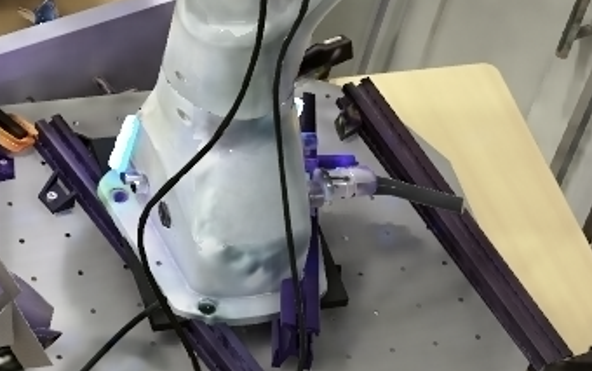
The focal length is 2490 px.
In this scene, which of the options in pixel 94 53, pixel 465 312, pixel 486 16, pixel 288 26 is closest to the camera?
pixel 288 26

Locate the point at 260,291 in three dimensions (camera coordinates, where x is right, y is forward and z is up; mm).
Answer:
(-29, 2049, -87)

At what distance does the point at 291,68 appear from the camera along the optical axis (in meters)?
1.98

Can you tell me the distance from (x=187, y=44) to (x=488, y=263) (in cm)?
36.2

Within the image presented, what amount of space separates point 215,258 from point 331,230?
0.18 metres

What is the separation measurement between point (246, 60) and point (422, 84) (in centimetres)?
40.6

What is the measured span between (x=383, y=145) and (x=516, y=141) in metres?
0.15

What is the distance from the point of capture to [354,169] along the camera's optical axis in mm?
2078

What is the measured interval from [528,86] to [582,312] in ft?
1.96

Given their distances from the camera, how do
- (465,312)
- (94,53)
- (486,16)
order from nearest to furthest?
(465,312), (94,53), (486,16)

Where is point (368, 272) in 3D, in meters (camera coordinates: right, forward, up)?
(0.062, 2.139, -0.075)

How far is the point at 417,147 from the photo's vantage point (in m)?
2.22

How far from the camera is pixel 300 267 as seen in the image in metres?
2.06

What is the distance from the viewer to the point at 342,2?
2.80 m

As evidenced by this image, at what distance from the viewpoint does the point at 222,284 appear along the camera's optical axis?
203.1 centimetres

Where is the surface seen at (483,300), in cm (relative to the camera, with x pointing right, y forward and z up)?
(16.2, 214.2, -9.9)

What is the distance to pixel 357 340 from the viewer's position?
82.15 inches

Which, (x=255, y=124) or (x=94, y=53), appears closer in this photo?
(x=255, y=124)

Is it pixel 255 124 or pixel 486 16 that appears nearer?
pixel 255 124

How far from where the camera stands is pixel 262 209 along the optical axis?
2.02 m

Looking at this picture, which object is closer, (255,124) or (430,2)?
(255,124)

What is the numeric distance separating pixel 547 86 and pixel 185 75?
788 millimetres

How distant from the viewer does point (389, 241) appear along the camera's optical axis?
7.111 ft
